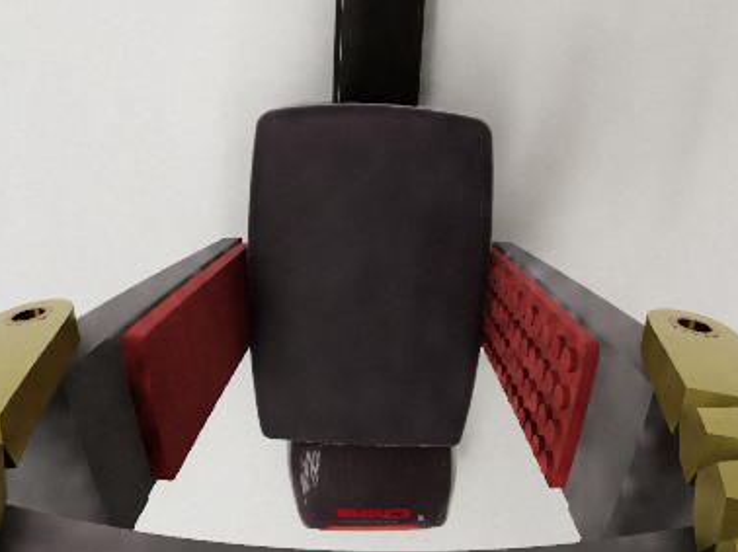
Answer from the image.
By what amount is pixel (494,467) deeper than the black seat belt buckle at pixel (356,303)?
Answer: 7.1 cm.
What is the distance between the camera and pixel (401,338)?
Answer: 9.3 cm.
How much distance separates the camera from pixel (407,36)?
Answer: 8.9 cm.
